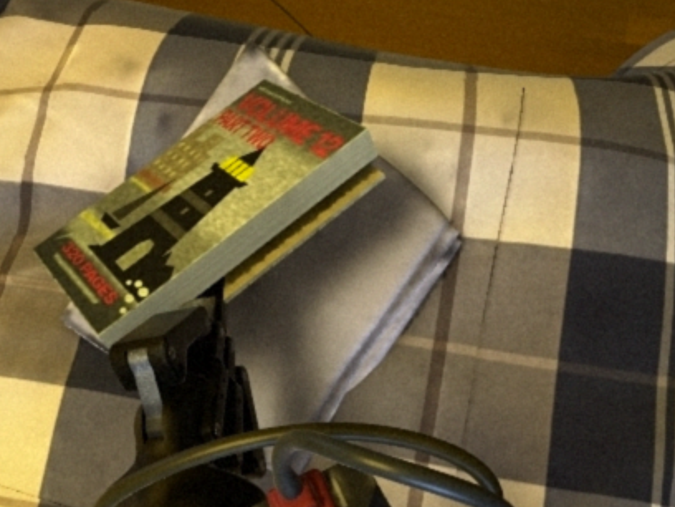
Measured point to point, the book @ (224, 176) and the point at (348, 492) are 9 inches apart.
The vector from the point at (556, 106) to the point at (111, 388) has a length of 14 inches.
The depth of the book @ (224, 176) is 18 inches.
The point at (252, 193) is at a depth of 17 inches.
The range from the camera to the point at (502, 381) is 21 inches.
